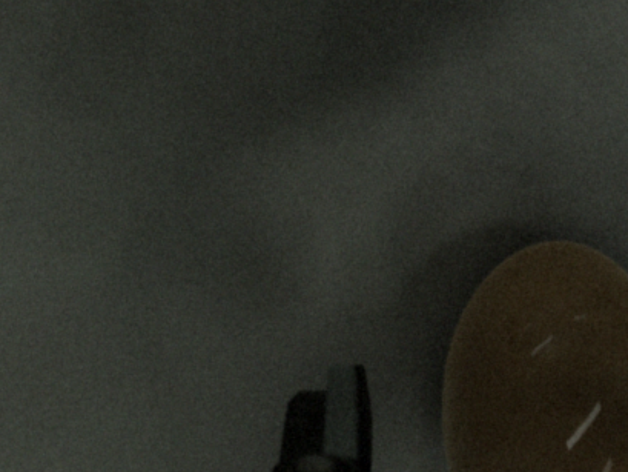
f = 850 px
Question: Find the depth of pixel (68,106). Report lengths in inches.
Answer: about 7 inches

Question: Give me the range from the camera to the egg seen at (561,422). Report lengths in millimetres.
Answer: about 145 millimetres

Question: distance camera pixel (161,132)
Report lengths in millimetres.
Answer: about 179 millimetres

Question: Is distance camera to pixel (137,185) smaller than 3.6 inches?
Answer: no

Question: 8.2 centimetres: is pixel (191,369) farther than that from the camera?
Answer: yes

